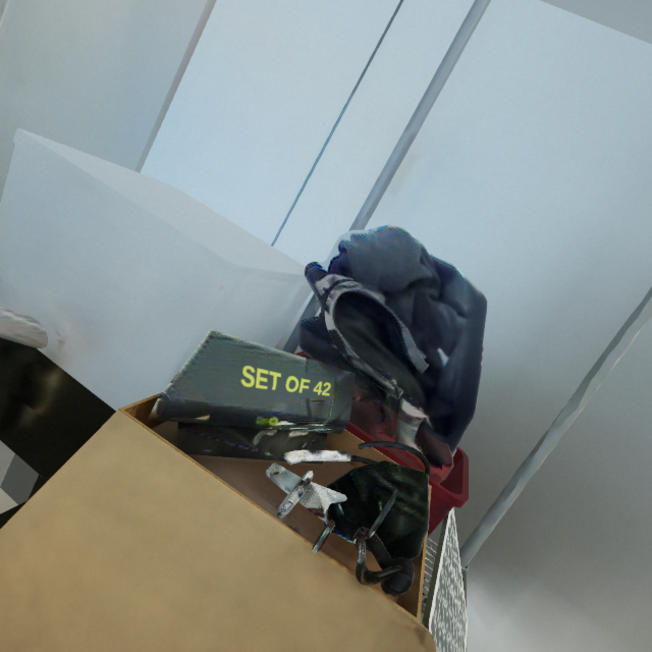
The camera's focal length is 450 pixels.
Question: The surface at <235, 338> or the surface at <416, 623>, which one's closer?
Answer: The surface at <416, 623>.

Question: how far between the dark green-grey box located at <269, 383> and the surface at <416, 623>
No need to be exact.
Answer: 27 centimeters.

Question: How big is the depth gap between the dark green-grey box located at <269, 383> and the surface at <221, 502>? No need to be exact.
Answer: 13 centimeters.

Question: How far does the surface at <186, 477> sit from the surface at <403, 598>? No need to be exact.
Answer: 23 centimeters.

